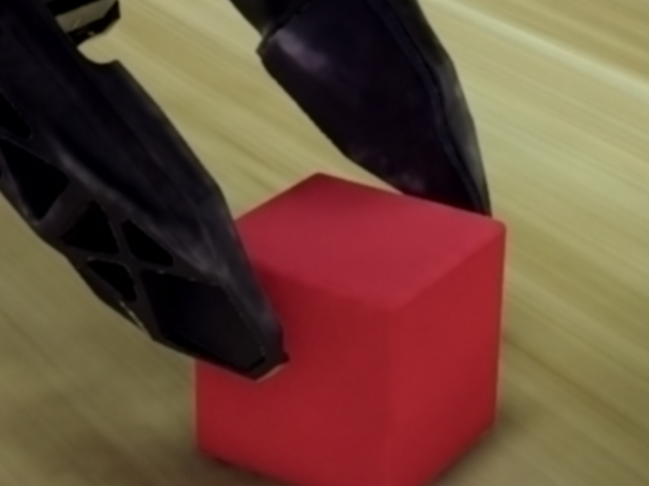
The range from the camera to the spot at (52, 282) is 0.37 m.
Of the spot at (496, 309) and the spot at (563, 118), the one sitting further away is the spot at (563, 118).
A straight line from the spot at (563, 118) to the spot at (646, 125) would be 0.02 m long.
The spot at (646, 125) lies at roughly 0.45 m from the camera.
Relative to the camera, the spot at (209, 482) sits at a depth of 0.30 m.
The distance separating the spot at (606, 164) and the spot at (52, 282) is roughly 0.14 m.
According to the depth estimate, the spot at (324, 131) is 0.34 m from the camera.
